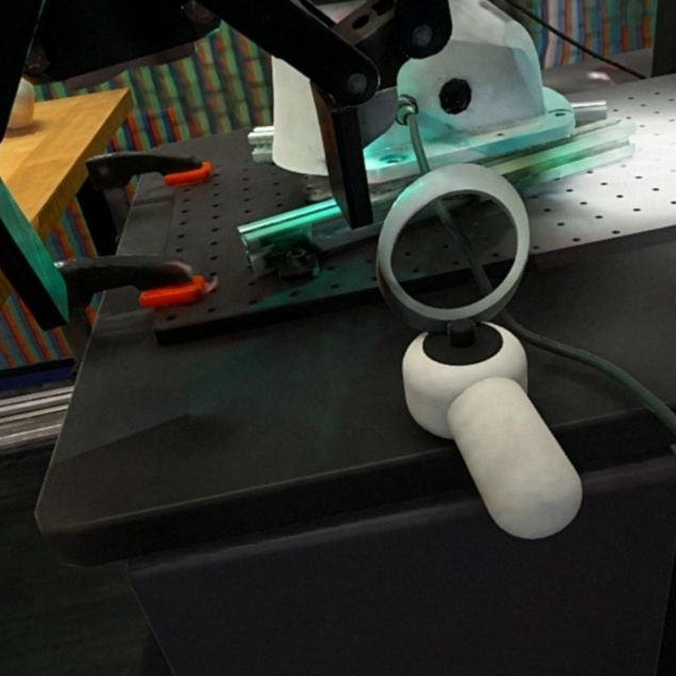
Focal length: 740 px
If I'm looking through this camera, how far away is the controller at column 485, row 370? -> 0.31 m.
Please tell me the depth of point column 364, row 62 as seen from the camera. -> 0.18 m.
Relative to the camera, is point column 74, row 297 nearer than point column 128, row 15? Answer yes or no. -> No.
What margin of depth does point column 473, row 50 have over point column 513, row 633? -> 0.11 m.
What's the distance to point column 114, row 264 from the camera position? -> 0.46 m.
How far apart, point to point, are point column 528, row 102 and the controller at column 485, row 370? -> 0.28 m.
